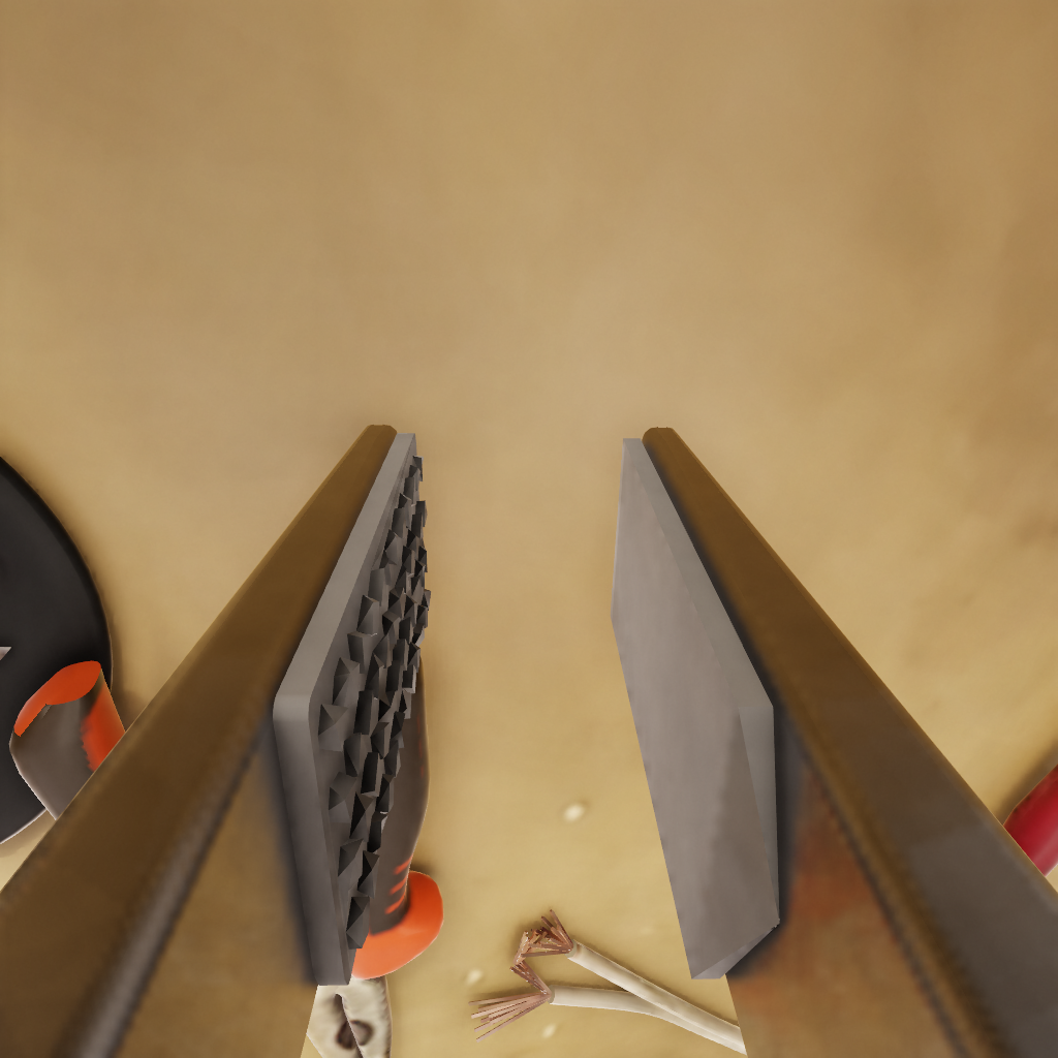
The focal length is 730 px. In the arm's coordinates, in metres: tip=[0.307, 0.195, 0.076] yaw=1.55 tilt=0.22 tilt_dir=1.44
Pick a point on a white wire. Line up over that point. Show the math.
White wire: pixel (719, 1033)
Where the gripper would land: (468, 426)
Gap right in the image ~ 0.072 m
Gap up in the image ~ -0.198 m
Image right, in the arm's axes = (cos(yaw), sin(yaw)) = (cos(1.55), sin(1.55)) = (0.021, 1.000)
Image up, in the arm's axes = (-sin(yaw), cos(yaw)) = (-1.000, 0.021)
Move = gap right * image right + gap up * image up = 0.072 * (0.021, 1.000) + (-0.198) * (-1.000, 0.021) = (0.200, 0.068) m
New position = tip + move = (0.307, 0.195) + (0.200, 0.068) = (0.507, 0.263) m
Length of the move = sqrt(0.200**2 + 0.068**2) = 0.211 m
Lined up before the move (within 0.02 m)? 0.211 >= 0.02, so no
